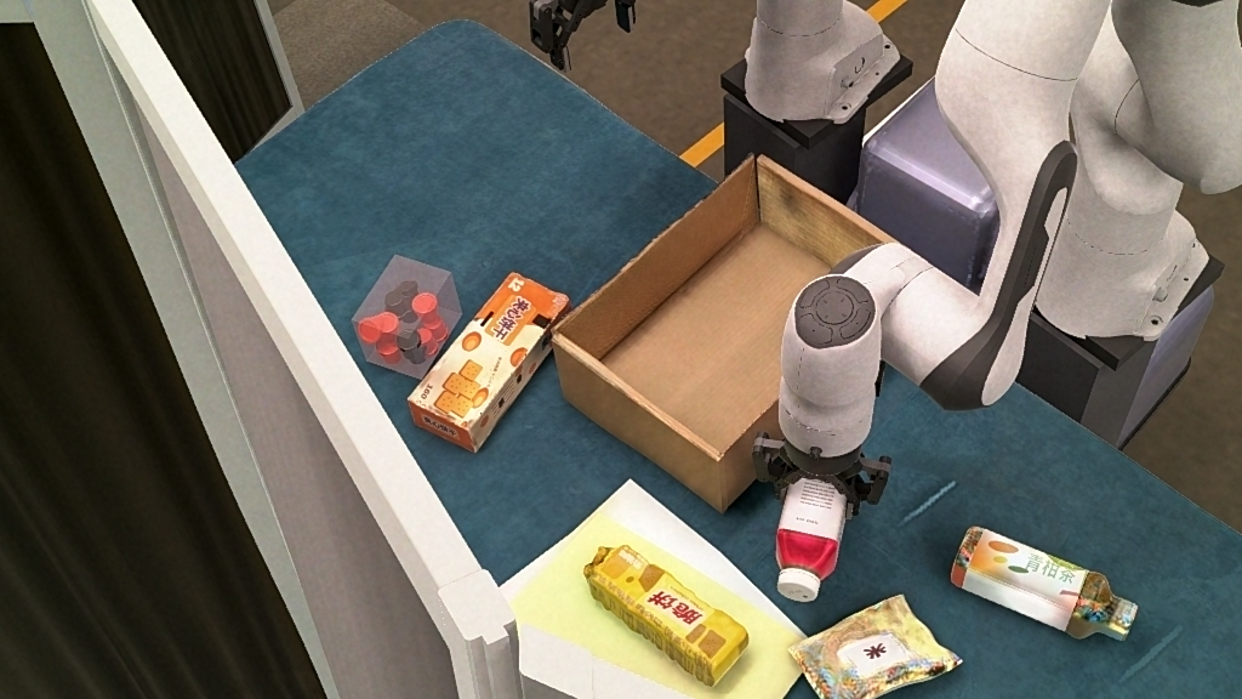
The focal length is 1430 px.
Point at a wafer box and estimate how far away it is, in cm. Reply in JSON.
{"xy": [486, 371], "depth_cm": 167.2}
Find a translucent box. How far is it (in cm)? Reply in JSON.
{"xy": [416, 329], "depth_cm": 168.0}
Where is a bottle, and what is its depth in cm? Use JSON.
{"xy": [998, 574], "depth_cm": 147.1}
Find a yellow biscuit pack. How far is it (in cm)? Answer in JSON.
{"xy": [668, 604], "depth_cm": 147.7}
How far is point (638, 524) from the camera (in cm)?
159.5
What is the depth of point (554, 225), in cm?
186.7
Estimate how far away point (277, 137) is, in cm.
199.6
